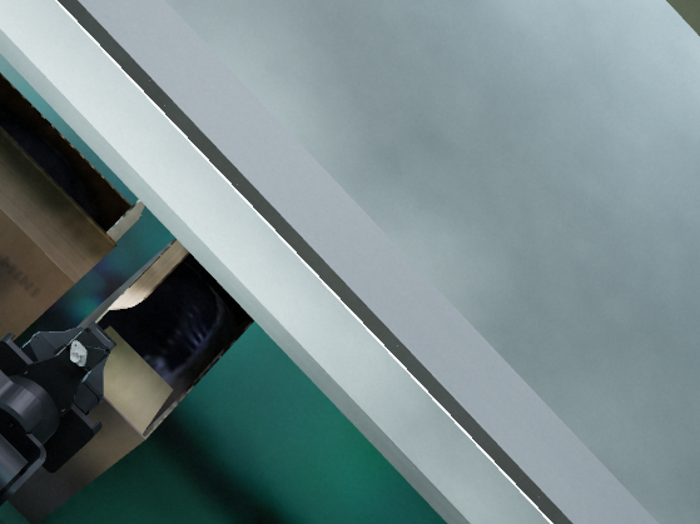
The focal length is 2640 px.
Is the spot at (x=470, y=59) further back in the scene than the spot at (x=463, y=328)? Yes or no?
yes

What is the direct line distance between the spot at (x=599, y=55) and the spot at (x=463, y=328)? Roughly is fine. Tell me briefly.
About 0.5 meters apart.

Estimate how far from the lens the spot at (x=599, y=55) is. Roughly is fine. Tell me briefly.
Roughly 2.1 meters.

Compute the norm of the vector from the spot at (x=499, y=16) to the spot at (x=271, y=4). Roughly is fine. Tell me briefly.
It comes to 0.2 meters.

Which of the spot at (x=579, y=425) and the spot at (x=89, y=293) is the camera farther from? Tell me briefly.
The spot at (x=89, y=293) is the farther one.

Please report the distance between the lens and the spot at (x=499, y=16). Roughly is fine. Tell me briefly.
I'd say 2.0 meters.

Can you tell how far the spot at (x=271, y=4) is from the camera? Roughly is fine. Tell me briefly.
1.9 meters, roughly.

